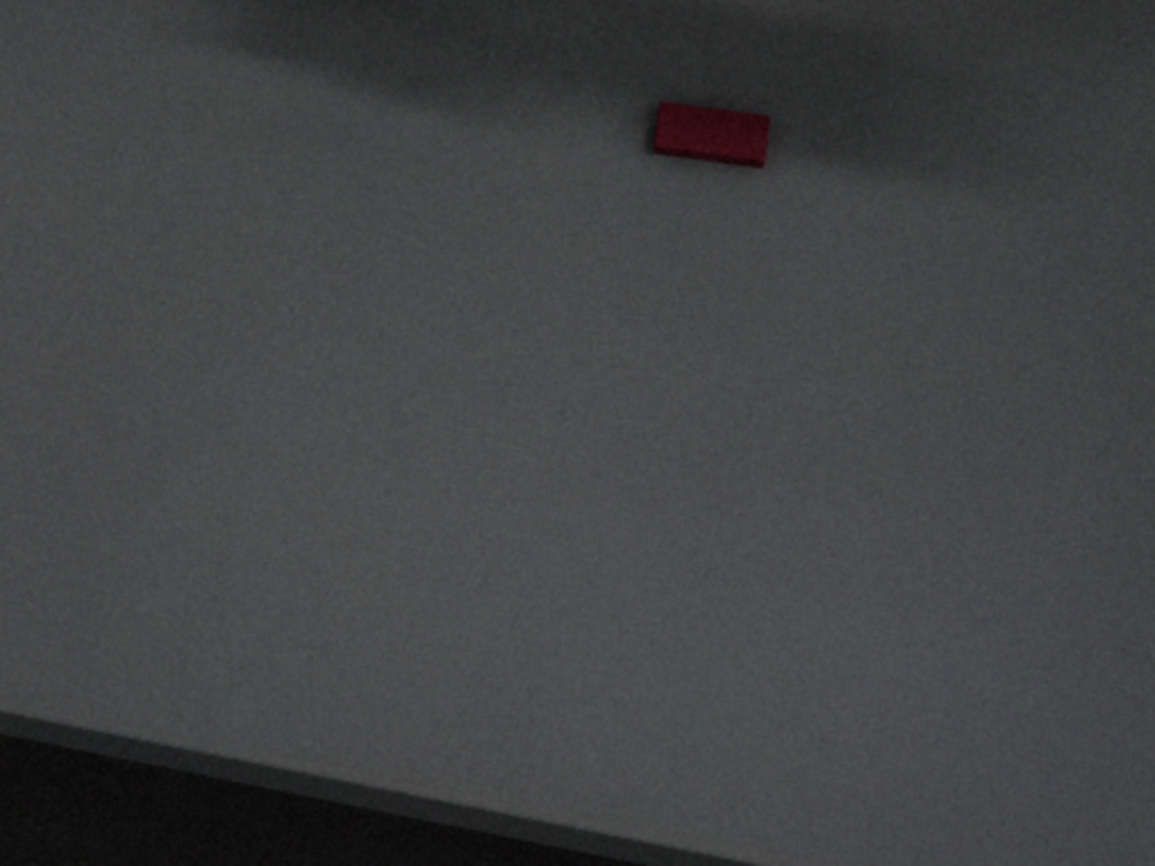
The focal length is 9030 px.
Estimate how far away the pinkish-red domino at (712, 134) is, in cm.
353.3
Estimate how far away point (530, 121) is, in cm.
355.7
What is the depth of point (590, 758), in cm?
343.0
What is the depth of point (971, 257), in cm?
353.5
